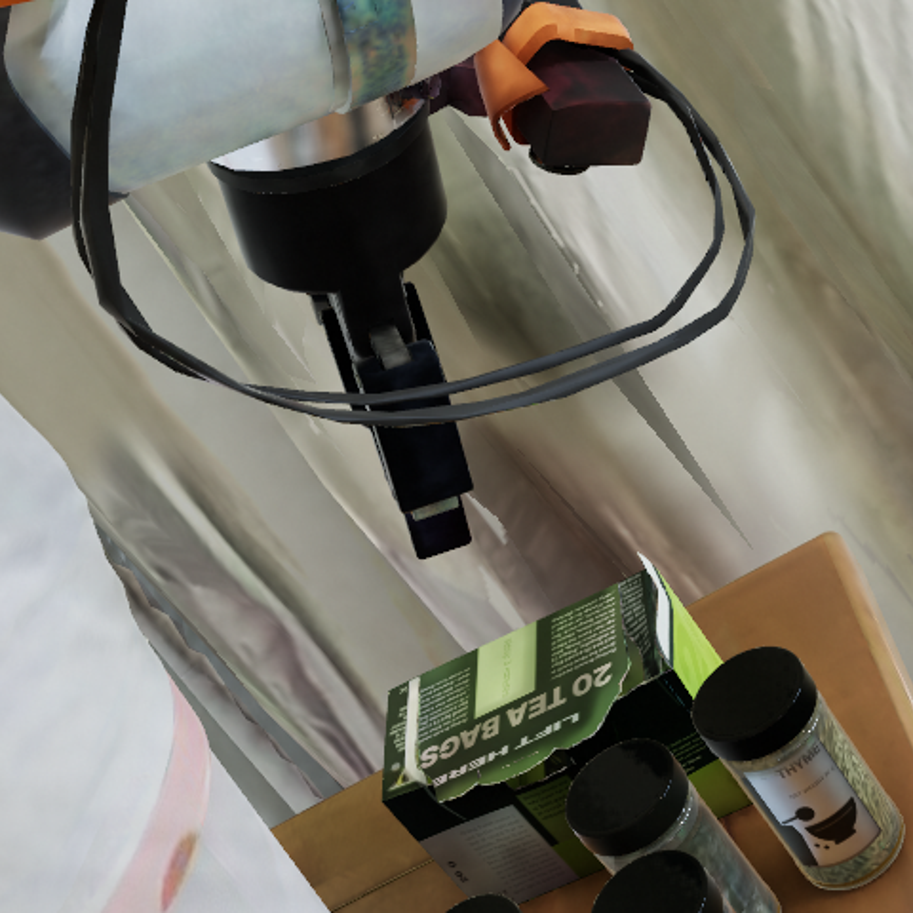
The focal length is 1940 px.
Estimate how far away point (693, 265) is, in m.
1.311
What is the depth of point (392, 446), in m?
0.650
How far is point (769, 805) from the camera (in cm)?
70.5
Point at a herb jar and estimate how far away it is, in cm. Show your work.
Location: (818, 826)
Endpoints: (774, 833), (870, 768)
Span in the image = sqrt((870 - 774)**2 + (833 - 768)**2) = 116 px
Physical span ~ 4.3 cm
Distance = focal length * physical span / span in the image = 1940 * 4.3 / 116 = 71.9 cm
